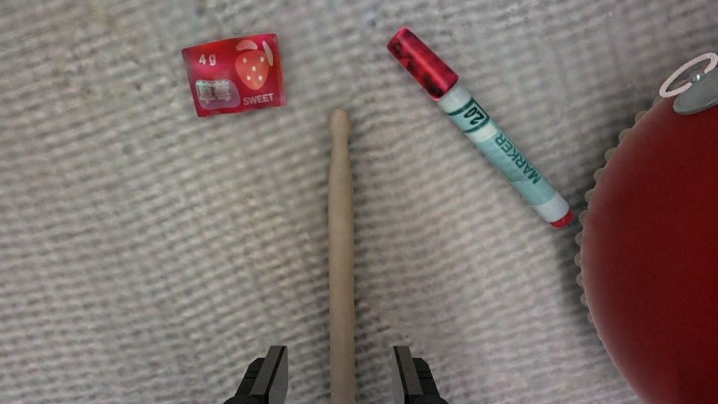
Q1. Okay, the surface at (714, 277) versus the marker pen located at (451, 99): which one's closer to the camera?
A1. The surface at (714, 277).

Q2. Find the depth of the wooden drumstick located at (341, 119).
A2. Roughly 0.233 metres.

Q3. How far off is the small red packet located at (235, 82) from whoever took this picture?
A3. Roughly 0.232 metres.

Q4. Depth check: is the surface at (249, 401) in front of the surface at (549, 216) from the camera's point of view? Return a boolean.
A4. True

